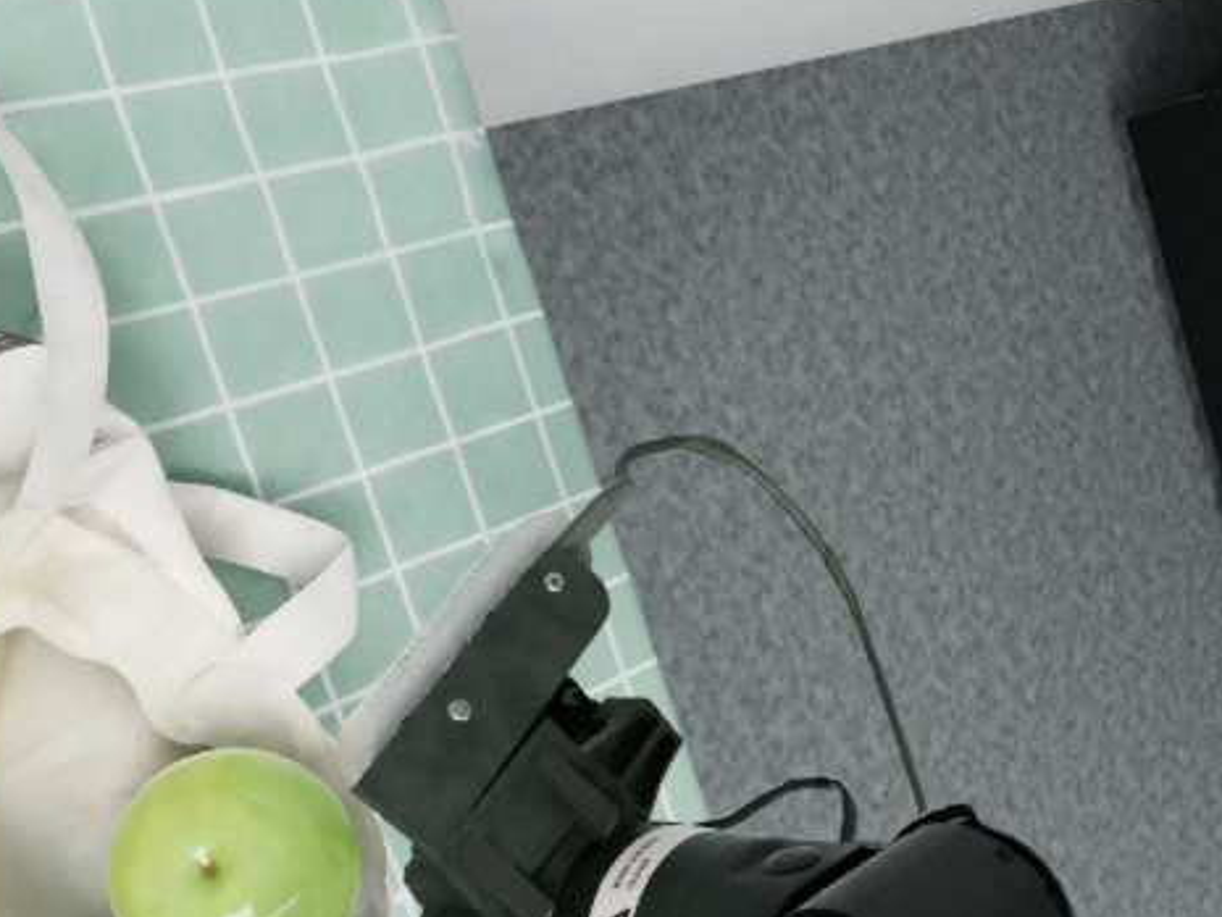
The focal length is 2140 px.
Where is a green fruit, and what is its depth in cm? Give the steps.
Pixel: (282, 886)
Edge pixels: (105, 869), (360, 869)
Apparent size = 360 - 105 = 255 px
Actual size ≈ 7.8 cm
Depth = focal length * actual size / apparent size = 2140 * 7.8 / 255 = 65.5 cm
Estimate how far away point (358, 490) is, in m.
0.82
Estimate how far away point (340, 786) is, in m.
0.74
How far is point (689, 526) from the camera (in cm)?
201.4
